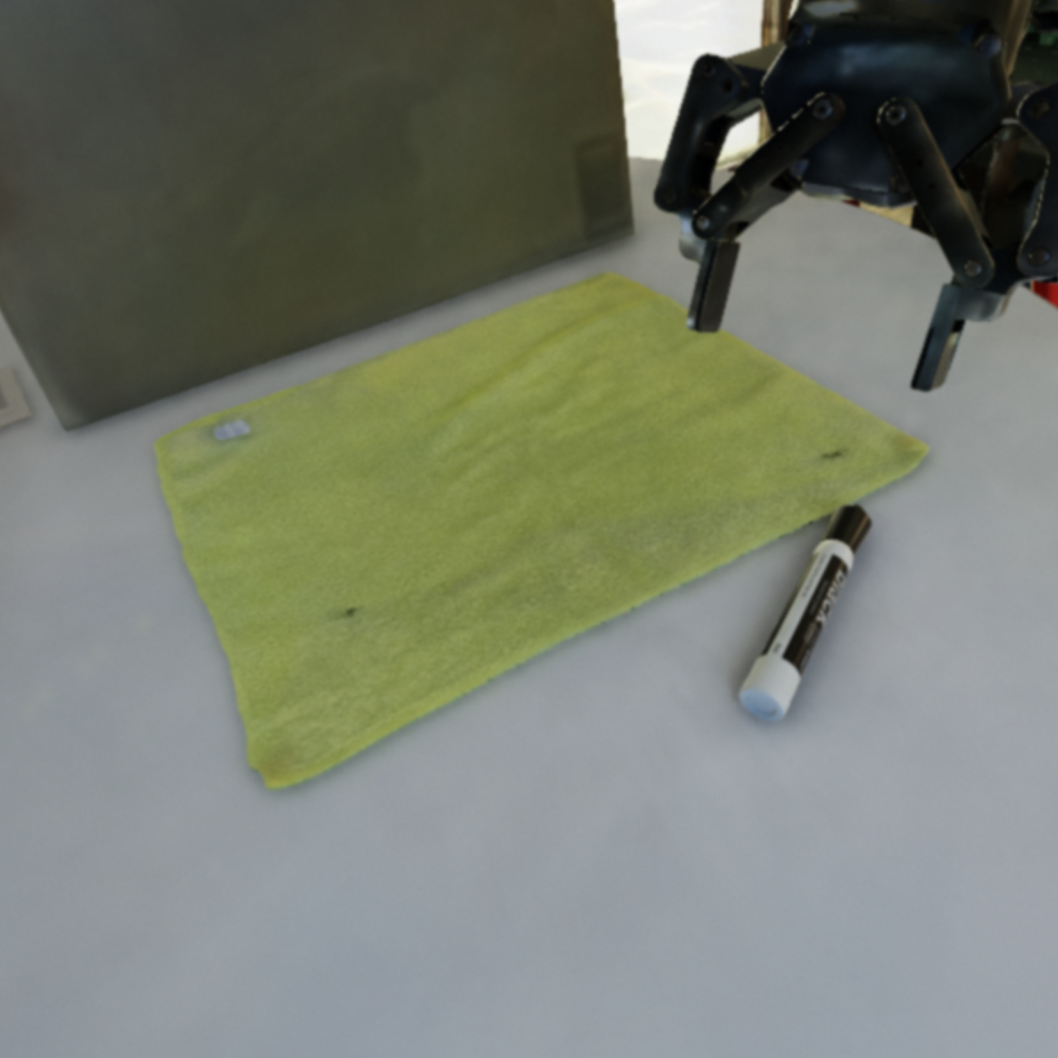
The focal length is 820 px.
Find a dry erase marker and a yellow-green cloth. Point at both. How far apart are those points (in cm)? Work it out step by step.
Dry erase marker: at (771, 705), depth ≈ 31.6 cm
Yellow-green cloth: at (687, 444), depth ≈ 45.9 cm
Offset in the image plane ≈ 10.9 cm
Depth offset = 45.9 - 31.6 = 14.3 cm
Total distance = sqrt(offset in the image plane^2 + depth offset^2) = sqrt(10.9^2 + 14.3^2) = 18.0 cm
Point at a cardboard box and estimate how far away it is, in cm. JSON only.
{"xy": [322, 117], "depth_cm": 54.8}
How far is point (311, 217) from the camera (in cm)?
57.9
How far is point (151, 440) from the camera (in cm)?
56.1
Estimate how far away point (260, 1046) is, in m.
0.260
